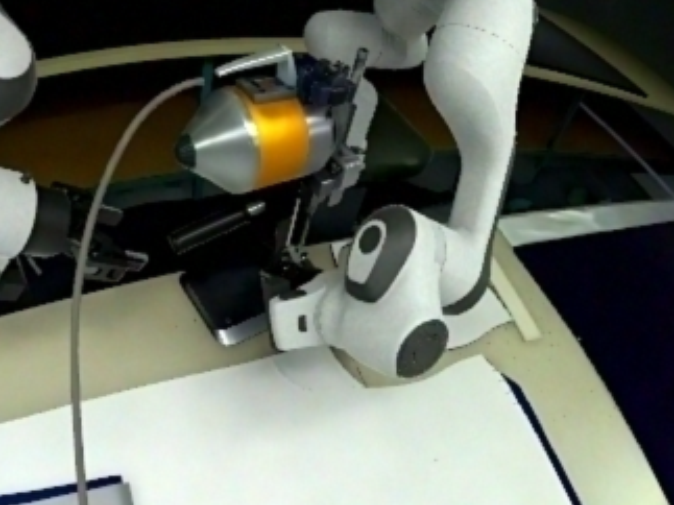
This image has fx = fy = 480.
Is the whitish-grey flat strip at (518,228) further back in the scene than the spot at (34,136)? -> No.
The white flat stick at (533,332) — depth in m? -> Roughly 0.931 meters.
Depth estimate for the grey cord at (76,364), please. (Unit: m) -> Roughly 0.355 meters.
